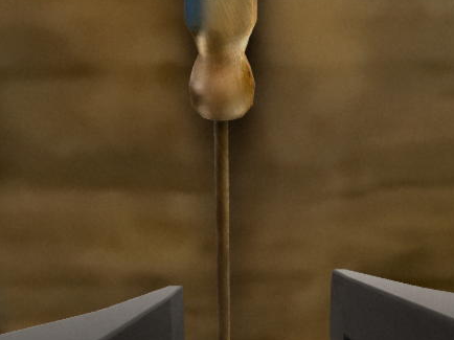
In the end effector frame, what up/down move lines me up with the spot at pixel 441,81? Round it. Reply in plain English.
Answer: For the arm to point straight at the spot at pixel 441,81, its up/down shift in the gripper's own frame is 0.04m up.
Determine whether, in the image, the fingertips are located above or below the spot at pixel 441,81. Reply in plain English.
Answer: In the image, the fingertips are below the spot at pixel 441,81.
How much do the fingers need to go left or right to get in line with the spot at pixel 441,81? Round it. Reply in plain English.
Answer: The left/right displacement of the spot at pixel 441,81 relative to the tool tip is 0.04m right.
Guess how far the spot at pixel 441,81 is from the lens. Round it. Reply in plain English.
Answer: The spot at pixel 441,81 has a depth from the camera of 0.12m.
